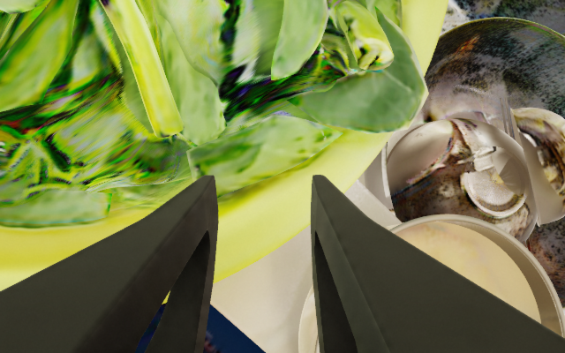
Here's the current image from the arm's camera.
Estimate how far from the lens the green leaf located at (377,113) is.
(A) 18 cm
(B) 33 cm
(C) 61 cm
Answer: (A) 18 cm
Could you estimate how far the surface at (252,42) is from the camera?
(A) 17 cm
(B) 30 cm
(C) 52 cm
Answer: (A) 17 cm
the green stalk located at (149,74) further than 34 cm from cam
(A) Yes
(B) No
Answer: (B) No
Camera-to-surface at (117,101) range?
(A) 10 cm
(B) 18 cm
Answer: (B) 18 cm
how far away is the surface at (326,298) from the camera in this shot
(A) 5 cm
(B) 10 cm
Answer: (B) 10 cm
What's the z-distance of the surface at (229,341) from the camera?
(A) 33 cm
(B) 64 cm
(C) 238 cm
(D) 124 cm
Answer: (A) 33 cm
Is the surface at (280,18) out past 6.9 cm from the camera?
(A) Yes
(B) No
Answer: (A) Yes
